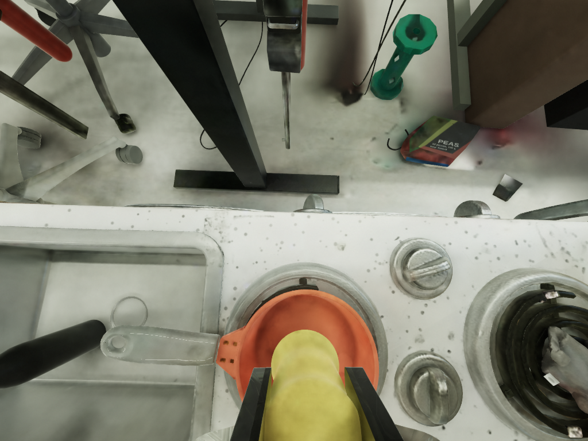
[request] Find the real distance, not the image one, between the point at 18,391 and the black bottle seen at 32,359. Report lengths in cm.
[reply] Best guess: 10.5 cm.
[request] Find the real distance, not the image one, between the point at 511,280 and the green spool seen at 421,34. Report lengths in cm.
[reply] Best guess: 82.1 cm.
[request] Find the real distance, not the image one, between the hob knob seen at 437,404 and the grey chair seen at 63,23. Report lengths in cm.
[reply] Best guess: 130.4 cm.
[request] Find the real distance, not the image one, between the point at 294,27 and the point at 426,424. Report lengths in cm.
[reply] Best guess: 29.2 cm.
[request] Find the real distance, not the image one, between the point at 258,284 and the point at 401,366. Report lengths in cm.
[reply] Best guess: 13.5 cm.
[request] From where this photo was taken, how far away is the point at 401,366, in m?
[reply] Maybe 0.167 m.
